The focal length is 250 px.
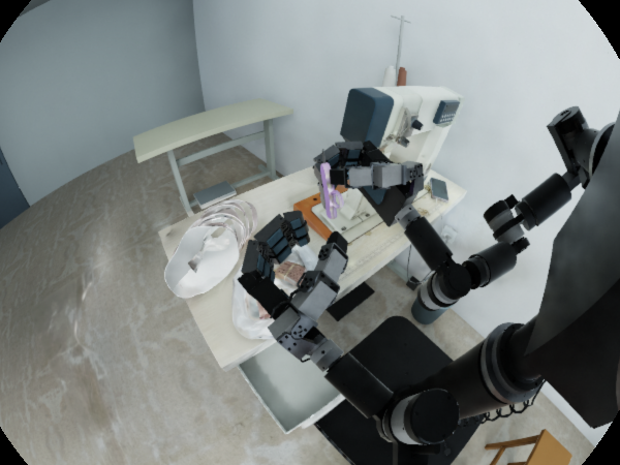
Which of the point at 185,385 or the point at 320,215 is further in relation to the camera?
the point at 185,385

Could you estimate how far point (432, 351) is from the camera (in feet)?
2.798

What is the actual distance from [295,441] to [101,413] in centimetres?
113.8

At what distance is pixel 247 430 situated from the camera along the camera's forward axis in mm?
910

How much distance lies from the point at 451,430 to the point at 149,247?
215.1cm

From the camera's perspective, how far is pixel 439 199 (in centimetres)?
92.8

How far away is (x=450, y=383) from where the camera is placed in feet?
1.325

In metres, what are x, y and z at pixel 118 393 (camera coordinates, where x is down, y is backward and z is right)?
(0.931, -0.913, -1.105)

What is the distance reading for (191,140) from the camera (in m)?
1.413

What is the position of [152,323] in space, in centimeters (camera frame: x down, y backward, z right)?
(58.0, -127.9, -99.7)

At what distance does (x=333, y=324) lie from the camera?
1.365 m

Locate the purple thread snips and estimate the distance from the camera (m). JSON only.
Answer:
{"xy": [328, 188], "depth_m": 0.410}

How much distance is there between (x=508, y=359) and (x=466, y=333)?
1.283 metres

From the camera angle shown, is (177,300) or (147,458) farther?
(177,300)

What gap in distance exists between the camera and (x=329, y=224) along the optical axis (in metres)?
0.787

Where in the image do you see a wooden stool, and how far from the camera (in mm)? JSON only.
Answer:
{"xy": [489, 445], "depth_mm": 716}

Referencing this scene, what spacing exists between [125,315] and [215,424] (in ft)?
3.120

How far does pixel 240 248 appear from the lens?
709 millimetres

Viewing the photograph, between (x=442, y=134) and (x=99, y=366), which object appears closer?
(x=442, y=134)
